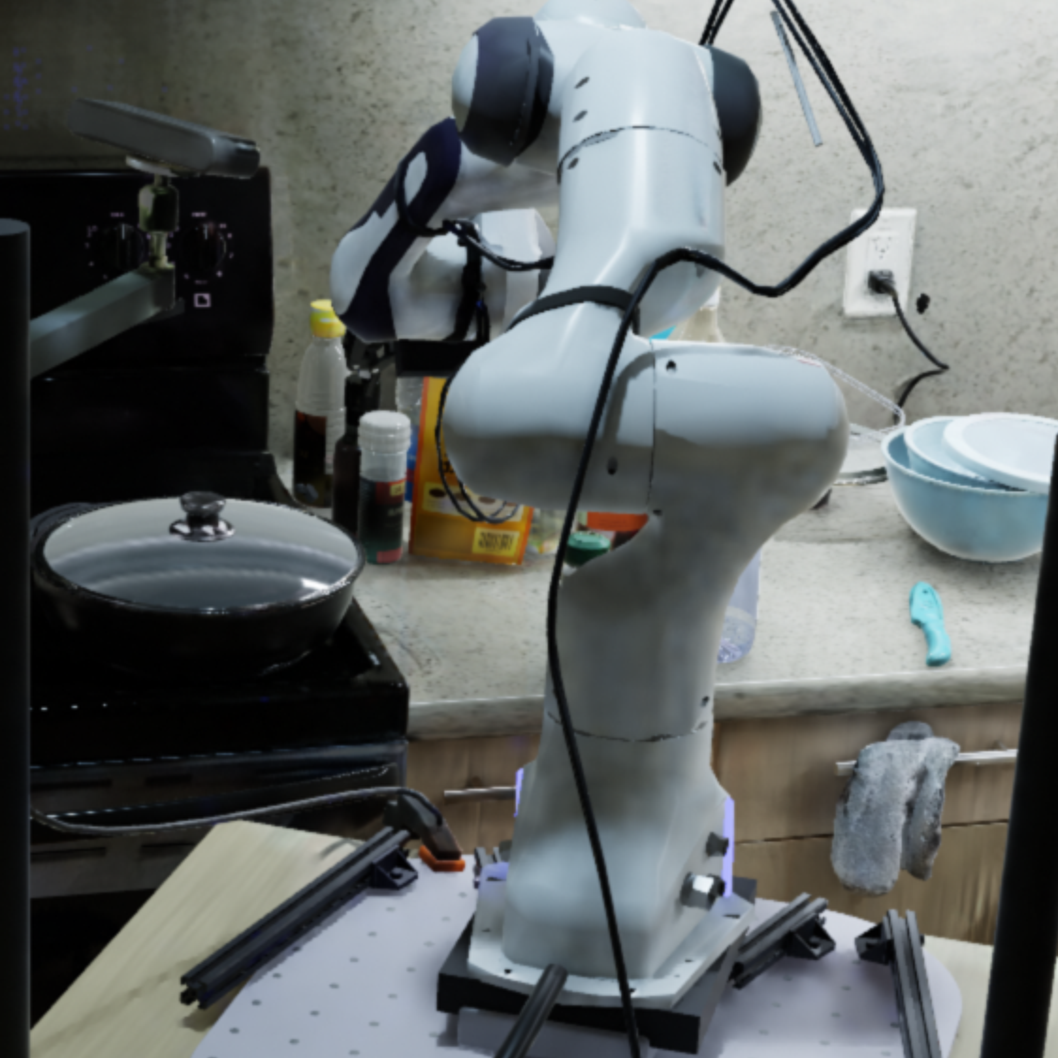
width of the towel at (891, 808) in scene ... 9 centimetres.
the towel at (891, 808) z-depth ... 282 centimetres.
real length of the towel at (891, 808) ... 16 centimetres.
